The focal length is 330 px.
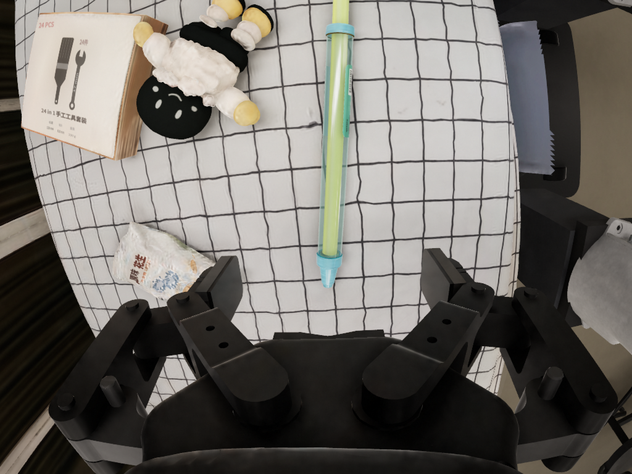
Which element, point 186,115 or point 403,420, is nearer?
point 403,420

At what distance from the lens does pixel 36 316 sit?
55.3 centimetres

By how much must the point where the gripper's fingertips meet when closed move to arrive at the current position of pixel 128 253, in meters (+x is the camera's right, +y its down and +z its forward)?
(-0.258, 0.009, 0.234)

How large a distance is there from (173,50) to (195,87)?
51 millimetres

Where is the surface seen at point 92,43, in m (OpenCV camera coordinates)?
(-0.260, -0.225, 0.269)

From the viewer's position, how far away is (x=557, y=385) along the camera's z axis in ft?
0.187

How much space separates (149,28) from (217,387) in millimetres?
345

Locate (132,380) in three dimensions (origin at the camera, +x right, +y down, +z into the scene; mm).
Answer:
(-55, 43, 81)

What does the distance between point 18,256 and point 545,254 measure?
1.002 metres

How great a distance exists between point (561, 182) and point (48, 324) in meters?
1.566

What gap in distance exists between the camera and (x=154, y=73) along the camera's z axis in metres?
0.274

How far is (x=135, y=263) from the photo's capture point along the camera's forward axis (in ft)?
1.263

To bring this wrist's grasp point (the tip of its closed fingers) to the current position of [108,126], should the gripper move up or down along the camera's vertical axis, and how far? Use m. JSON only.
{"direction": "up", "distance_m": 0.141}

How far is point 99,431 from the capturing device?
57 millimetres

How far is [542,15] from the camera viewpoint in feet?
1.314

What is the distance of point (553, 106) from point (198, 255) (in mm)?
1079

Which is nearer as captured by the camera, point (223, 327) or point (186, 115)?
point (223, 327)

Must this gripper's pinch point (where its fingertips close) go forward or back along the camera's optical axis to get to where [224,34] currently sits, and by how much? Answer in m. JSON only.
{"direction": "forward", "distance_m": 0.126}

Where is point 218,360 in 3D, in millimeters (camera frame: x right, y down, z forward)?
(-22, 28, 68)

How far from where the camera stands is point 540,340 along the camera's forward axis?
0.237 feet

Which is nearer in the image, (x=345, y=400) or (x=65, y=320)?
(x=345, y=400)

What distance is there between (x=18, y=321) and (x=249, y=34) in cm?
74.0

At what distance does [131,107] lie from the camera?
12.39 inches

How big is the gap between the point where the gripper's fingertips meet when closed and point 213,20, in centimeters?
27.3

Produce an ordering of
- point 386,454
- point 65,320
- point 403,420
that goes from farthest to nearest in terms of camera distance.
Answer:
point 65,320
point 403,420
point 386,454

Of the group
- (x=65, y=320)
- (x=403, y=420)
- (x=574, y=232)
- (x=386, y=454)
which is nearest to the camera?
(x=386, y=454)

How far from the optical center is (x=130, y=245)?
1.247 feet
